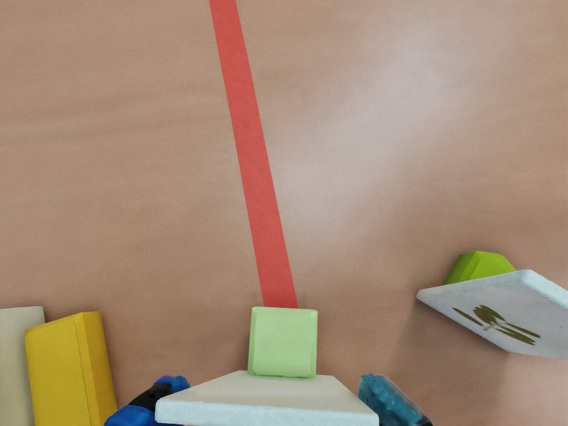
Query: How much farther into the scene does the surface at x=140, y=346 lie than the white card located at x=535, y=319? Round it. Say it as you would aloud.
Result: Seven centimetres
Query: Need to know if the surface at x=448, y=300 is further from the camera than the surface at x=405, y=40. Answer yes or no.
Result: No
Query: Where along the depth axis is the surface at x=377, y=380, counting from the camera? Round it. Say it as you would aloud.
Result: Eleven centimetres
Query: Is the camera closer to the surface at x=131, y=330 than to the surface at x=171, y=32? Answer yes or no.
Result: Yes
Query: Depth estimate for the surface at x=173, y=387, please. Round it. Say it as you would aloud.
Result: Eleven centimetres
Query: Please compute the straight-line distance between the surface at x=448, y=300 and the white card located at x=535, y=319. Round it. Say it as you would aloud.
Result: Four centimetres
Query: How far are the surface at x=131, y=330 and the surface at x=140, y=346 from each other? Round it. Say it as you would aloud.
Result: One centimetre
